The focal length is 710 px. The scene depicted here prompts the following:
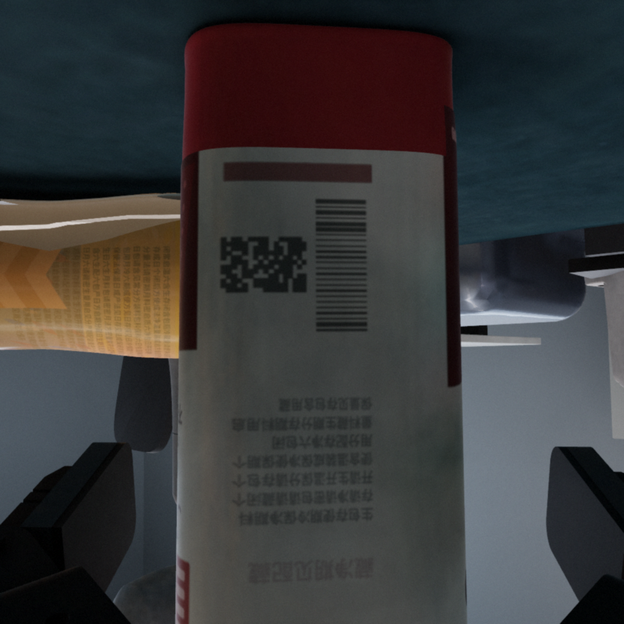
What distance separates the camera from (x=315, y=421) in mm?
136

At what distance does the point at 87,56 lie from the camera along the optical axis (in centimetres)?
15.9

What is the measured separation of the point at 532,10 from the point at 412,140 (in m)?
0.034

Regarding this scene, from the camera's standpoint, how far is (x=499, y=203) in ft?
1.017

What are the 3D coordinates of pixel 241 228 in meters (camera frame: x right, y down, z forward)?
(-0.014, -0.016, 0.138)

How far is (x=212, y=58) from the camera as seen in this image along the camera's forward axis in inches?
5.61

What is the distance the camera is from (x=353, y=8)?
0.139 metres

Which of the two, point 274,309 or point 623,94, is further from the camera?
point 623,94

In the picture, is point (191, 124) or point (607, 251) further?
point (607, 251)

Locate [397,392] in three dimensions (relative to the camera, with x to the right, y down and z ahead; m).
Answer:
(0.017, 0.016, 0.139)

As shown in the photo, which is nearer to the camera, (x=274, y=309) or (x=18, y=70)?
(x=274, y=309)

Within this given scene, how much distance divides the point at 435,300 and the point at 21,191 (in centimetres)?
20.0

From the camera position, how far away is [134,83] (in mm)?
174

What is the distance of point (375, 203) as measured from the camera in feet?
0.464

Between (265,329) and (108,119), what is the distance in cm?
9.8

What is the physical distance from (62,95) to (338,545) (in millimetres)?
130

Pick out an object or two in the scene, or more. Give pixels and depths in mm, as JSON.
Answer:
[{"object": "red white juice bottle", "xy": [269, 232], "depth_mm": 138}]

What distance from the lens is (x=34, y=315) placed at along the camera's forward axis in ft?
0.838
